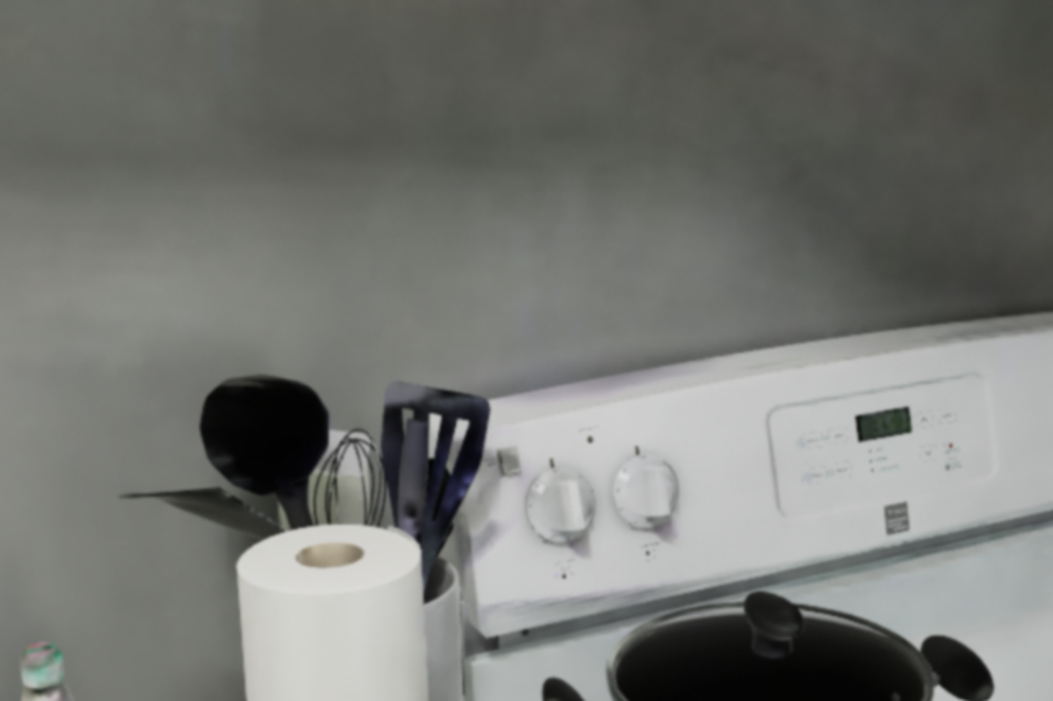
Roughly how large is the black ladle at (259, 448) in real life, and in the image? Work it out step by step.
Actual size ≈ 8.3 cm
Edge pixels: (201, 437), (320, 460)
Apparent size = sqrt((320 - 201)^2 + (460 - 437)^2) = 121 px
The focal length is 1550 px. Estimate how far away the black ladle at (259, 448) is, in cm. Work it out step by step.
Depth = focal length * actual size / apparent size = 1550 * 8.3 / 121 = 106.3 cm
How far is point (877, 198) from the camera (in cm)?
135.2
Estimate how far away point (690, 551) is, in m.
1.212
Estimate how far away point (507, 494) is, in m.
1.139
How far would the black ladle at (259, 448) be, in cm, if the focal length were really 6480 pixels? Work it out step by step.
Depth = focal length * actual size / apparent size = 6480 * 8.3 / 121 = 444.5 cm
